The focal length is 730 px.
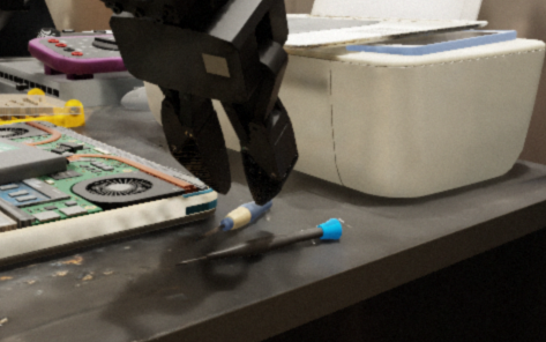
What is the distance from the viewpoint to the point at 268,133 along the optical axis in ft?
1.413

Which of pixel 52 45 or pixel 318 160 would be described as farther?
pixel 52 45

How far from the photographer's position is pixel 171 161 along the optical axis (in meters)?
0.706

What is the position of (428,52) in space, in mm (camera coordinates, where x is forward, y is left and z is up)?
(564, -122, 92)

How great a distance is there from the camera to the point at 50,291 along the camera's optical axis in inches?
16.28

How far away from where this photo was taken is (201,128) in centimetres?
46.6

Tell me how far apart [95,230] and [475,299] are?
0.296 metres

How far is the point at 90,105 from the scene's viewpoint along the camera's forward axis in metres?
0.988

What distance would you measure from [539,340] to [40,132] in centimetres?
50.9

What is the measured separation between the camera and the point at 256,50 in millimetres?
380

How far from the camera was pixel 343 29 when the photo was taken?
734mm

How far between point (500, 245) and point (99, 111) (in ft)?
1.888

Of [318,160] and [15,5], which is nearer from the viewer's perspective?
[318,160]

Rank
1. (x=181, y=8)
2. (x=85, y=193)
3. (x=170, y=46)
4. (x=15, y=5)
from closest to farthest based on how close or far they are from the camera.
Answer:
(x=181, y=8)
(x=170, y=46)
(x=85, y=193)
(x=15, y=5)

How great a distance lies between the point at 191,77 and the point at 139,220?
13.8cm

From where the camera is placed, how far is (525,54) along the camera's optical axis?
610 mm

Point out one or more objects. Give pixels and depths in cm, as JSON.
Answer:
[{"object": "white vented panel", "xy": [324, 37], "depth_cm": 66.1}, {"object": "blue capped black screwdriver", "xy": [261, 246], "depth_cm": 46.6}]

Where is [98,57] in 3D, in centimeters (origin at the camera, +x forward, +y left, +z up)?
(98.6, 23.5, 15.4)
